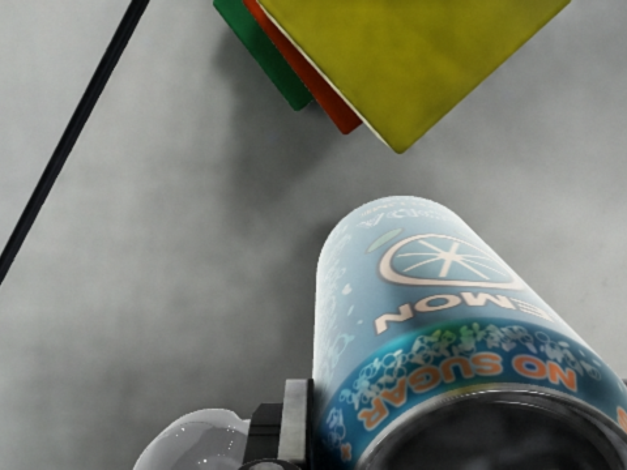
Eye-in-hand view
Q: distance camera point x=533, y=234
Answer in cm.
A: Maybe 31.1cm.
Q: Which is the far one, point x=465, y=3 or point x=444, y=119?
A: Point x=444, y=119 is deeper.
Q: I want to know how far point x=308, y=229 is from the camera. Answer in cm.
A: Approximately 31.1cm.
